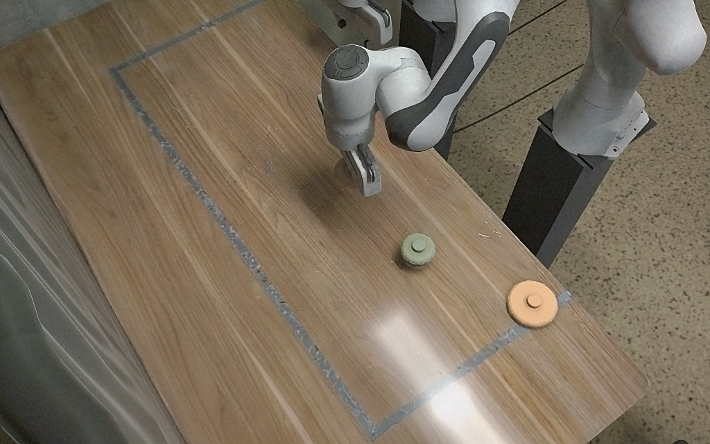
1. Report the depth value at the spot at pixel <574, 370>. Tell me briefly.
About 1.14 metres.
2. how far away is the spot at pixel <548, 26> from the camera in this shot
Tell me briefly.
The depth is 2.78 metres.
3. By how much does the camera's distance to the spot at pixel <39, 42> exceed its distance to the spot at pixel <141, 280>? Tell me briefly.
About 0.32 metres.
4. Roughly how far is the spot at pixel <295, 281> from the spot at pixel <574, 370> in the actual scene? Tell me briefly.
approx 0.54 metres
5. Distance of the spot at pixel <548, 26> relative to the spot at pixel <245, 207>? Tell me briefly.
Approximately 2.00 metres.
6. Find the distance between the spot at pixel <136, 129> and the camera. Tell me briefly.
The depth is 1.42 metres.
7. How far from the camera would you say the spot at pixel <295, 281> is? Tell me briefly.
Roughly 1.23 metres from the viewpoint.
